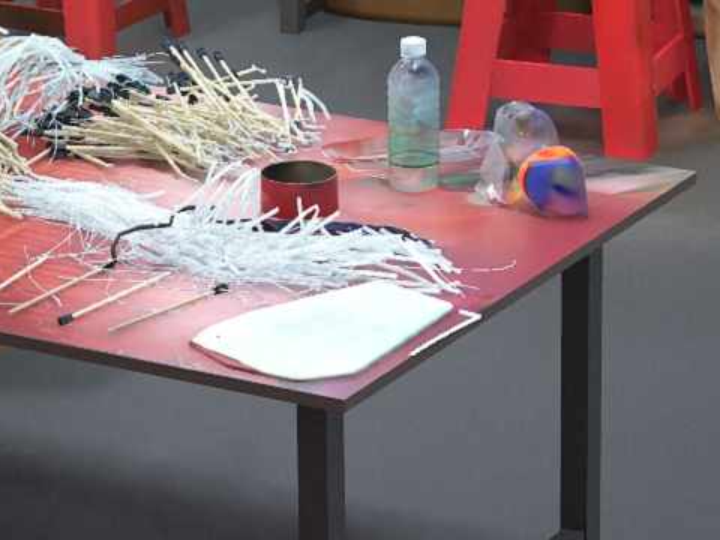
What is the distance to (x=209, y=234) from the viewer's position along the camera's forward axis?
4.781 m

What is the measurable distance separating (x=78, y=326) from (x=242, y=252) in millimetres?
287

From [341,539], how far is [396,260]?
0.380 m

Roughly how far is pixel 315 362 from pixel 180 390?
5.735 feet

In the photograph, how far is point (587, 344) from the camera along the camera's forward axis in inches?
200.17

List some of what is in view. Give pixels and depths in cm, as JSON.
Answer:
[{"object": "white sheet", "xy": [350, 332], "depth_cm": 448.1}, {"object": "clear water bottle", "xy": [422, 155], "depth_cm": 495.9}]

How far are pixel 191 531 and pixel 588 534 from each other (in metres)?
0.687

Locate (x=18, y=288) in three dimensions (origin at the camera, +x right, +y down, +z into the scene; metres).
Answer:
(-0.410, 0.023, 4.659)

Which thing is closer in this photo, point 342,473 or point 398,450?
point 342,473

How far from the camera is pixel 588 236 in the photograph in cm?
481.7

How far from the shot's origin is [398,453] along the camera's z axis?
5.863 m

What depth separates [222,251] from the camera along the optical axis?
185.29 inches

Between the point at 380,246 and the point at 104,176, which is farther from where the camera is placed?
the point at 104,176

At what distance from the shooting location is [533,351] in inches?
246.71

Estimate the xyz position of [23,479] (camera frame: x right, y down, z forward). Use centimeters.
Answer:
(-50.3, 31.2, 578.6)

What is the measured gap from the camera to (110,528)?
5.606m

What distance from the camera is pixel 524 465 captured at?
5.812m

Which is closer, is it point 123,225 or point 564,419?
point 123,225
